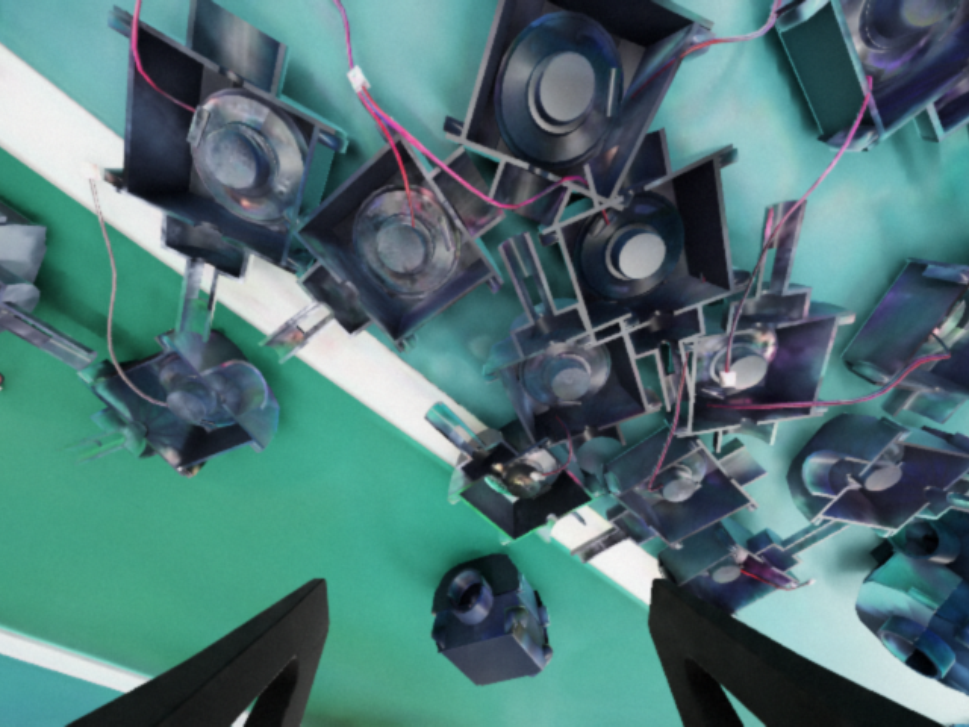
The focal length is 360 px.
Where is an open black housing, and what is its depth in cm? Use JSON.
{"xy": [368, 252], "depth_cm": 15.8}
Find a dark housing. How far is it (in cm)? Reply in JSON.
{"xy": [223, 85], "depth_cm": 13.9}
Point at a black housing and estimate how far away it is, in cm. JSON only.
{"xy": [167, 390], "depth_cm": 19.3}
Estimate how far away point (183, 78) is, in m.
0.130
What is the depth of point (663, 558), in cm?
26.0
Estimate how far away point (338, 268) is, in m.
0.148
